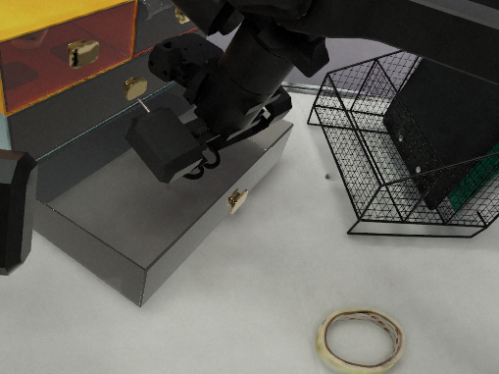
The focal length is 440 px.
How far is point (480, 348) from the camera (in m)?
0.56
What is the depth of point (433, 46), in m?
0.29
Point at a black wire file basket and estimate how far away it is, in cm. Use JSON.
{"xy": [424, 236], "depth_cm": 67.4}
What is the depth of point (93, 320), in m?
0.45
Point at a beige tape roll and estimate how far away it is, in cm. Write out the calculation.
Pixel: (356, 371)
Edge pixels: (316, 333), (403, 351)
Apparent size = √((403 - 316)² + (351 - 333)²) = 89 px
Real size ≈ 10.3 cm
Depth = focal length × real size / apparent size = 440 × 10.3 / 89 = 50.9 cm
